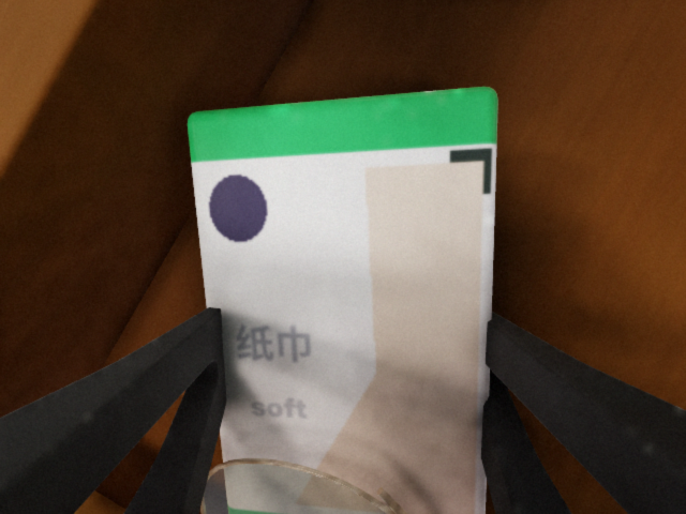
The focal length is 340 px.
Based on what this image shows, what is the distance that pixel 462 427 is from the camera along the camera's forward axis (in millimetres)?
76

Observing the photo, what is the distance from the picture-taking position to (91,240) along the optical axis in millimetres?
76

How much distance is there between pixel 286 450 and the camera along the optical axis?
0.084m

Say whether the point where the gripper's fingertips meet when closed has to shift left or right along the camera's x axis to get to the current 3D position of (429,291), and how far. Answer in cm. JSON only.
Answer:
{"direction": "right", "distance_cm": 1.7}

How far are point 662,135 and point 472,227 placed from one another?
0.090 m

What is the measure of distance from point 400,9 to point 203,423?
0.422 feet

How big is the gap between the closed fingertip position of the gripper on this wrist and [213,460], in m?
0.072

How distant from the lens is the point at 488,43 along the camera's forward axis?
0.107m

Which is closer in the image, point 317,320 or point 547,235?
point 317,320

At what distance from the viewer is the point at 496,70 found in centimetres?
10.8

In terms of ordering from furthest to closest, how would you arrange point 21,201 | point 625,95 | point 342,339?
1. point 625,95
2. point 342,339
3. point 21,201

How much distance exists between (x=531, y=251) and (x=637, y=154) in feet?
0.146

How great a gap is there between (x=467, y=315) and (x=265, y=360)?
0.047m

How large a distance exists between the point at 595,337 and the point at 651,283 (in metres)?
0.025

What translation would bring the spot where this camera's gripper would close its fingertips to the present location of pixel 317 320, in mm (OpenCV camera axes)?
(-7, -2, -14)

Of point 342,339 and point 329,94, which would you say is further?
point 329,94

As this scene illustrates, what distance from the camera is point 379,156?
69 millimetres

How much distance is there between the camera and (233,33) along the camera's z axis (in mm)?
81

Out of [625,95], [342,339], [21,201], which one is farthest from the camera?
[625,95]

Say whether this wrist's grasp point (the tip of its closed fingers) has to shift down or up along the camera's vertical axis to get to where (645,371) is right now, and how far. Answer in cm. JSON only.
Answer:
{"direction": "down", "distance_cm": 2.0}

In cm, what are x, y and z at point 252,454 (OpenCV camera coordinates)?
(-2.3, 5.0, 8.5)

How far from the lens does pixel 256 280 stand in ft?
0.254

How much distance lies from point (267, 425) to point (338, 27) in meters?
0.118

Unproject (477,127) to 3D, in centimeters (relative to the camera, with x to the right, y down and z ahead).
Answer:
(2.6, -2.5, 6.5)

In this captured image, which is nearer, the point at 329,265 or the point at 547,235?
the point at 329,265

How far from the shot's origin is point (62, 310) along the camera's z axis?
0.080m

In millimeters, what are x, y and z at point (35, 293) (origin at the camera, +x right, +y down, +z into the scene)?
(-63, 8, 70)
